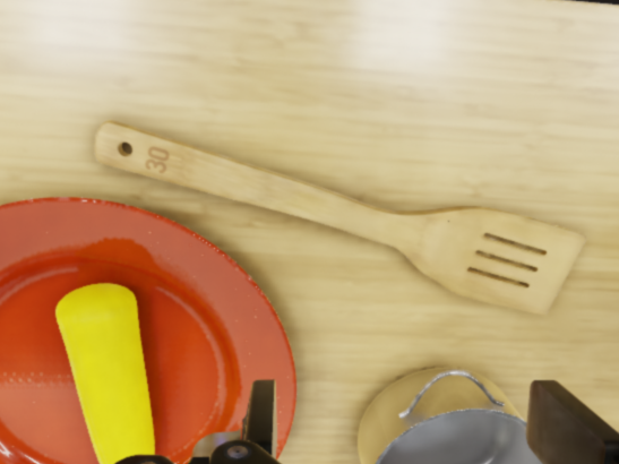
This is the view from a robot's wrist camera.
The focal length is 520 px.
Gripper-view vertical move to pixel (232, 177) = up
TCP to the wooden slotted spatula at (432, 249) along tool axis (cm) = 16.0
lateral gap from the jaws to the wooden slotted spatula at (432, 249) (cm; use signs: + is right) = 5.3
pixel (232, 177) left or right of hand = left
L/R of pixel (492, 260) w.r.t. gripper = right
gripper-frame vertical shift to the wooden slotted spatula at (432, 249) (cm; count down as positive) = -1.7
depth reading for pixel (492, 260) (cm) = 32.8
